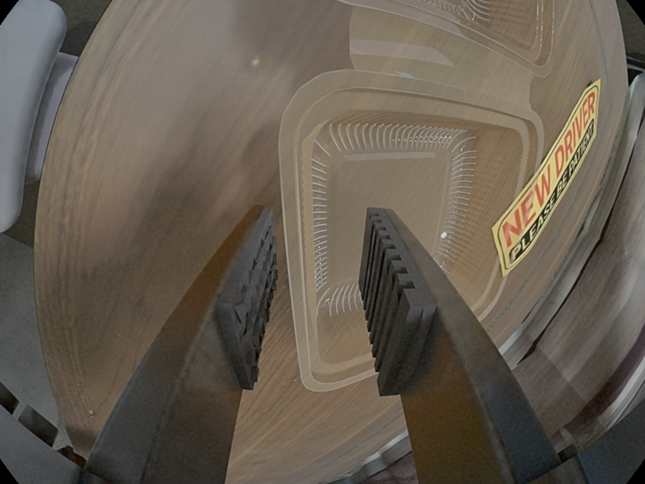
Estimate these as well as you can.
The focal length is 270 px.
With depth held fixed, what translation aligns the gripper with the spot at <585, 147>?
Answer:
right 339 mm; up 46 mm
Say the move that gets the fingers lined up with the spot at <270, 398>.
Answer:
left 43 mm; down 171 mm
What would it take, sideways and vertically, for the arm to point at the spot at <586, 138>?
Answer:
right 332 mm; up 57 mm
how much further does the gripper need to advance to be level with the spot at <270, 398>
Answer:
48 mm
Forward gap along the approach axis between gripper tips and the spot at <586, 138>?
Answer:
170 mm
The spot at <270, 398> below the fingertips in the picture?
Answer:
yes
